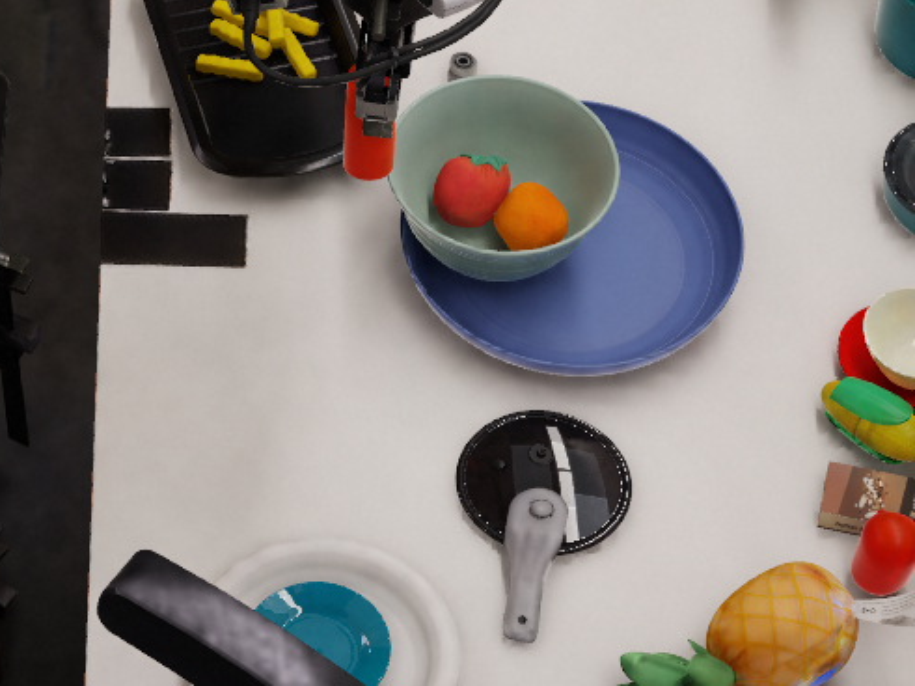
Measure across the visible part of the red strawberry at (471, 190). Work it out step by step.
Physical span ≈ 5.2 cm
Edges: (471, 155), (471, 226)
Span in the image = 226 - 155 = 71 px
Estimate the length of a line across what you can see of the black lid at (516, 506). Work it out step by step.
Physical span ≈ 10.7 cm
Edges: (456, 462), (576, 551)
Span in the image = √((576 - 456)² + (551 - 462)²) = 149 px
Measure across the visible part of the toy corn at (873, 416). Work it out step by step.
Physical span ≈ 4.3 cm
Edges: (855, 443), (890, 391)
Span in the image = √((890 - 855)² + (443 - 391)²) = 63 px
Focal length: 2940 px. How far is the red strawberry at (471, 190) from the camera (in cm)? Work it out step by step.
Depth = focal length × physical span / span in the image = 2940 × 5.2 / 71 = 215.3 cm
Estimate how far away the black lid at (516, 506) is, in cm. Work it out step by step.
Depth = focal length × physical span / span in the image = 2940 × 10.7 / 149 = 211.1 cm
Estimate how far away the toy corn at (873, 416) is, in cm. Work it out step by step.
Depth = focal length × physical span / span in the image = 2940 × 4.3 / 63 = 200.7 cm
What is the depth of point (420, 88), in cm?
226.1
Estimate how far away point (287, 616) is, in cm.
195.9
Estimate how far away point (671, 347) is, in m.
2.06
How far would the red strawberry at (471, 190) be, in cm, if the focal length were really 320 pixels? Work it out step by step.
Depth = focal length × physical span / span in the image = 320 × 5.2 / 71 = 23.4 cm
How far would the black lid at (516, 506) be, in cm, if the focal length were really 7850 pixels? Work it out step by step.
Depth = focal length × physical span / span in the image = 7850 × 10.7 / 149 = 563.7 cm
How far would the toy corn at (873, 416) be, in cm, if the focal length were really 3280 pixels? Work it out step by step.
Depth = focal length × physical span / span in the image = 3280 × 4.3 / 63 = 223.9 cm
